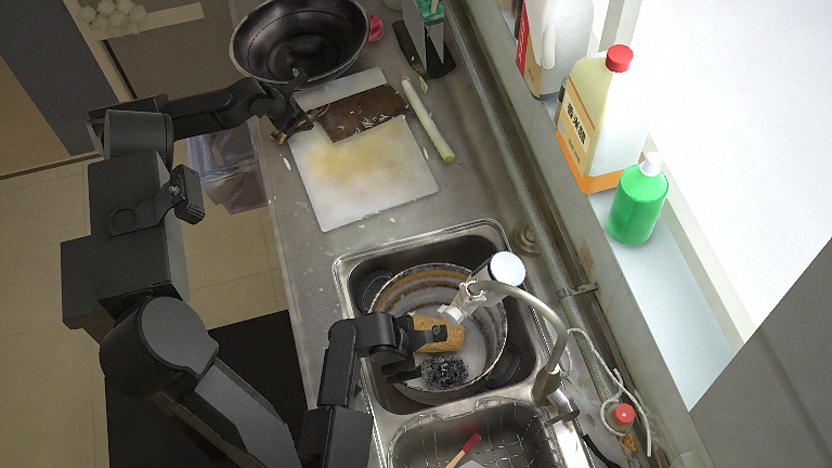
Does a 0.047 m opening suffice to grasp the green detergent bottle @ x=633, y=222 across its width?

No.

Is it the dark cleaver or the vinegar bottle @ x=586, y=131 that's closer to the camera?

The vinegar bottle.

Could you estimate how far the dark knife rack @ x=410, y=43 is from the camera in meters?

1.94 m.

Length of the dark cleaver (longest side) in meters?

0.21 m.

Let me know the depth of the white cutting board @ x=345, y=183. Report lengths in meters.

1.72 m.

